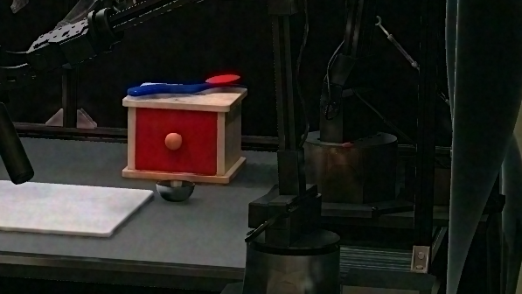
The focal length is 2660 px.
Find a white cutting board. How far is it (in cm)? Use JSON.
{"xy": [37, 202], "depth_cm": 344.5}
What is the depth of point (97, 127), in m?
3.926
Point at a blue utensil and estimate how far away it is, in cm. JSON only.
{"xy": [139, 92], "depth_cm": 364.4}
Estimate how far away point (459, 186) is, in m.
2.990
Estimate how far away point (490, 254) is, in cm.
374.4
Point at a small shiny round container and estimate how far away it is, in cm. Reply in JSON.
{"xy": [182, 186], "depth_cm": 352.8}
